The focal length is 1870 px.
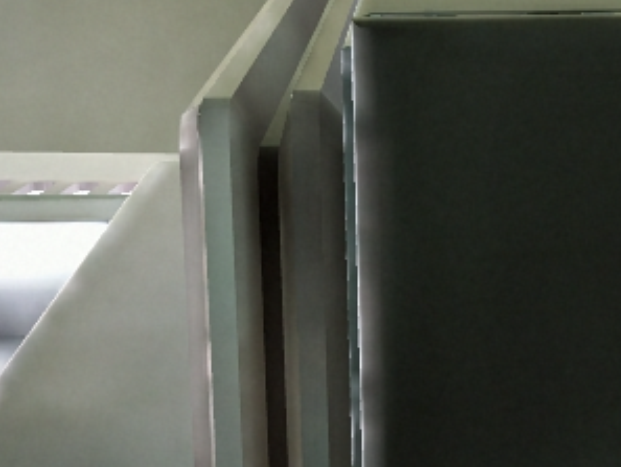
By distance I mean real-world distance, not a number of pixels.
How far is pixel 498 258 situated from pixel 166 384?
4.25 inches

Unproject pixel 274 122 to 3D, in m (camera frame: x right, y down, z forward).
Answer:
(-0.003, -0.009, 0.151)

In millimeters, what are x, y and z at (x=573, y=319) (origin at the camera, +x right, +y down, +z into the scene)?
(18, 6, 130)

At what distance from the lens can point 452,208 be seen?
0.13 meters

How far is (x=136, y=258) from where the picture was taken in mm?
293

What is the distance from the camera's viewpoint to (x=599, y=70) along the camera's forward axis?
0.412ft

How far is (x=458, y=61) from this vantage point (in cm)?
12.6

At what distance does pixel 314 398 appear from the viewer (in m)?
0.14

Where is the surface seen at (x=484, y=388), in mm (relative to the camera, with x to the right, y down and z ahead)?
(12, 11, 131)

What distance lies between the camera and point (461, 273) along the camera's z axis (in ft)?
0.42

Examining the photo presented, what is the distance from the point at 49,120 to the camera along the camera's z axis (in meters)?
0.88

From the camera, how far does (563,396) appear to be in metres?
0.13

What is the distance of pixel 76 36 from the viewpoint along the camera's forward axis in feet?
2.85
